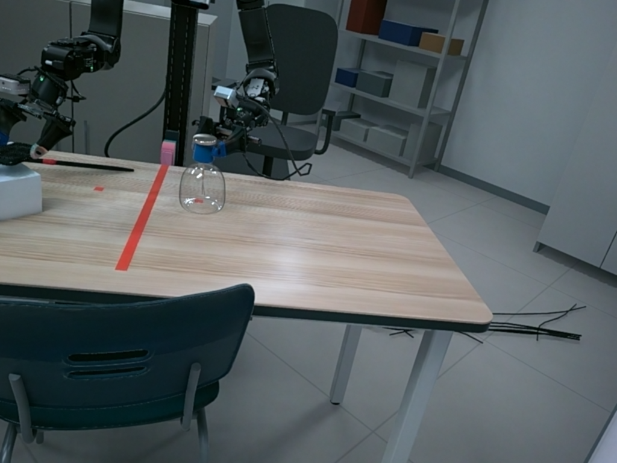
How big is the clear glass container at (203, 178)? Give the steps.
Physical span ≈ 10.5 cm
Edges: (202, 162), (202, 214)
Span in pixels = 214 − 162 = 52 px
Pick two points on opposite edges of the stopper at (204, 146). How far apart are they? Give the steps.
Physical span ≈ 6.1 cm
Edges: (204, 133), (204, 163)
Span in pixels = 163 − 133 = 30 px
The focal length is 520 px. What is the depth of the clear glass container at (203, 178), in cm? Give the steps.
Distance = focal length × physical span / span in pixels = 520 × 10.5 / 52 = 105.0 cm
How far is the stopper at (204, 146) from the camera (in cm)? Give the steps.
Distance = focal length × physical span / span in pixels = 520 × 6.1 / 30 = 105.7 cm
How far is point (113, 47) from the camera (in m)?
1.19
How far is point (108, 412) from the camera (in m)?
0.97
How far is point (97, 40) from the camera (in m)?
1.13
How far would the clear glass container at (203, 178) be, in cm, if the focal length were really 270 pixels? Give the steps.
Distance = focal length × physical span / span in pixels = 270 × 10.5 / 52 = 54.5 cm
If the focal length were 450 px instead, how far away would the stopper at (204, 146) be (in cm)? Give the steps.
Distance = focal length × physical span / span in pixels = 450 × 6.1 / 30 = 91.5 cm
